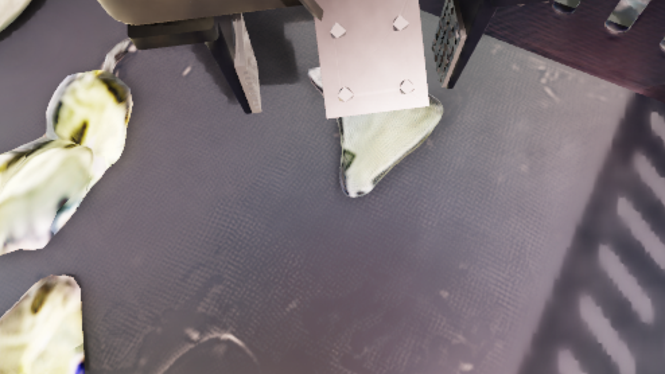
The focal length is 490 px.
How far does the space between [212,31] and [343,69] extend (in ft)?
0.156

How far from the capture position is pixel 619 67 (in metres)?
0.251

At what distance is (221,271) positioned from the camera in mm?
233

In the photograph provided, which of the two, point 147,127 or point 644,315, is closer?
point 644,315

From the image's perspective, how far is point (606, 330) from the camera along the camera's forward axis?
8.50 inches

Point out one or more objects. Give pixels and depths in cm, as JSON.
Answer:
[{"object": "yellow-green cabbage leaf", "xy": [82, 128], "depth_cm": 26.2}]

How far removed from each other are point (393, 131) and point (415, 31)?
0.126 m

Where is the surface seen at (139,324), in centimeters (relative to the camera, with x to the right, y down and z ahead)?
(-8.9, 6.3, 22.6)

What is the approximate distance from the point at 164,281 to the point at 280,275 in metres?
0.055

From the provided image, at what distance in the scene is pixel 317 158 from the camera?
0.833 ft

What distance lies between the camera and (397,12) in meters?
0.125

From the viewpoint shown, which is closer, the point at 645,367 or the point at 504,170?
the point at 645,367

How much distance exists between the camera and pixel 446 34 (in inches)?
7.85

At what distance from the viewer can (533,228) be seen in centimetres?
23.5

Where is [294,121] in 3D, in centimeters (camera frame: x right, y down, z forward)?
(-2.1, -3.5, 26.2)

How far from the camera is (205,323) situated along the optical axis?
22.5 centimetres

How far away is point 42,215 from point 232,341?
113 mm

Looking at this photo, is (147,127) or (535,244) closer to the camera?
(535,244)
